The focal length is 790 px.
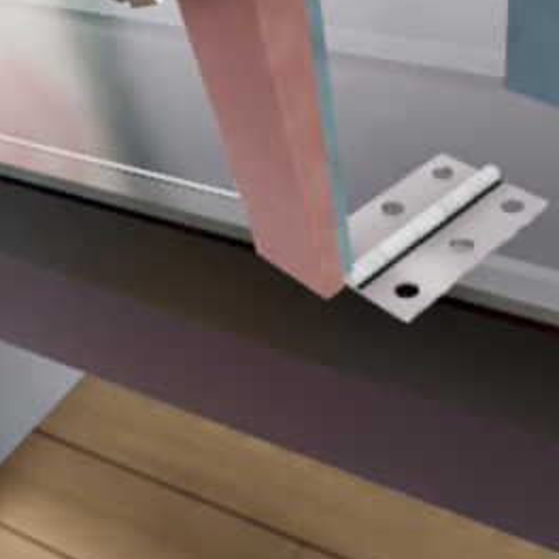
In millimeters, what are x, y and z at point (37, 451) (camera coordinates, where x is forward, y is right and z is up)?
(1223, -352, -254)

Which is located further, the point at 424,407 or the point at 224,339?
the point at 224,339

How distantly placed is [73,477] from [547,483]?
1029 mm

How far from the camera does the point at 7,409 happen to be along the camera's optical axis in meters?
1.202

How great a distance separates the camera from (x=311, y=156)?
12.2cm

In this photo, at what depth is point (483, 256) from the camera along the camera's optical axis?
0.166 metres

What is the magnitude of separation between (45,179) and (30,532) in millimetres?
1011

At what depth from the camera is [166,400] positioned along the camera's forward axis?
344mm

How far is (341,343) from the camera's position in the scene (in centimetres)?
21.3

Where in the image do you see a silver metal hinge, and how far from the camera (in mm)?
(375, 239), 175 mm

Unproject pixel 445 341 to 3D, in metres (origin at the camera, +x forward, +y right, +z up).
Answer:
(0.183, 0.040, -0.015)

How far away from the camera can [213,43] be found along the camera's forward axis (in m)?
0.117

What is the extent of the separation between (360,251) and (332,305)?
27 millimetres

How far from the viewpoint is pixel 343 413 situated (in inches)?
10.96

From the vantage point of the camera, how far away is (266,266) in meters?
0.196

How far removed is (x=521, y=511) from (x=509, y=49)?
6.26 inches
